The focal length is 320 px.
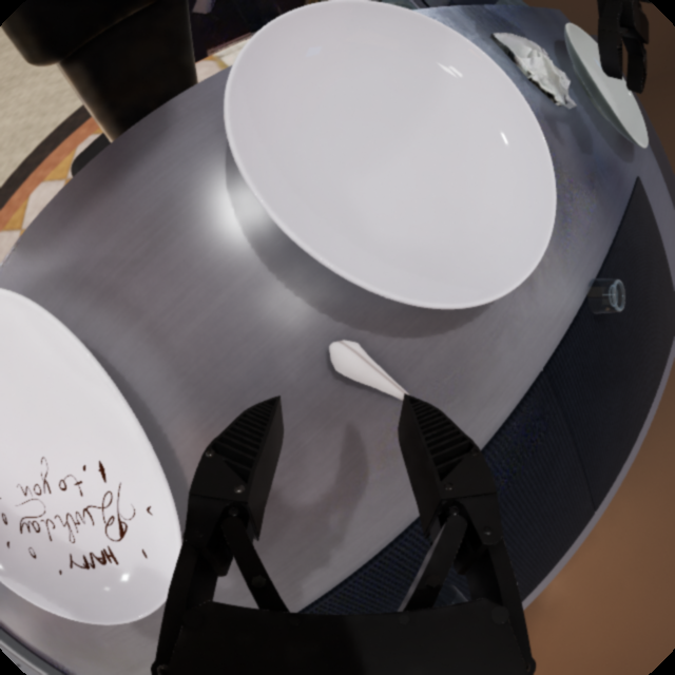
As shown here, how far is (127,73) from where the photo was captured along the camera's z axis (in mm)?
240

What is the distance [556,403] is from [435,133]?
34.1cm

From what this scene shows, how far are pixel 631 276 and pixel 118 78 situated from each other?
33.28 inches

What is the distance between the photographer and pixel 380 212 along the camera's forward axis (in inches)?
9.29

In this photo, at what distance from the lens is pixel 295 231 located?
0.600 feet

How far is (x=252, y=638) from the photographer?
0.04 m

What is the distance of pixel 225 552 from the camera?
0.284 ft

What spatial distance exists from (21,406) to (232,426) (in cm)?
22.4

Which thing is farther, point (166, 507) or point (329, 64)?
point (329, 64)

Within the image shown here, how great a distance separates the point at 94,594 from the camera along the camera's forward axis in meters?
0.17

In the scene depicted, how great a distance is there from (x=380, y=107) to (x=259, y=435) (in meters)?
0.28

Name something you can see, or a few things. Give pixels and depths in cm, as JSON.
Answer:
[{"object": "crumpled white napkin", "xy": [532, 69], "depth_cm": 28.1}, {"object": "dark mat", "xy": [590, 391], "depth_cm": 35.2}, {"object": "small glass", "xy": [603, 300], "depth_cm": 31.2}, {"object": "white plate", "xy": [605, 108], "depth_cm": 31.5}]

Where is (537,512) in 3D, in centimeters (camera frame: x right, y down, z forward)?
(28.5, 24.9, 34.0)

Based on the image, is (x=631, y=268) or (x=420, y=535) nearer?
(x=420, y=535)

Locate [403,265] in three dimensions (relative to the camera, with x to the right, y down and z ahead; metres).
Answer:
(0.049, -0.054, 0.228)

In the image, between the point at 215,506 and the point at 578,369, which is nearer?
the point at 215,506

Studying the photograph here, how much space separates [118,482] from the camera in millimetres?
189

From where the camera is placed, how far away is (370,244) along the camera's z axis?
0.23 meters
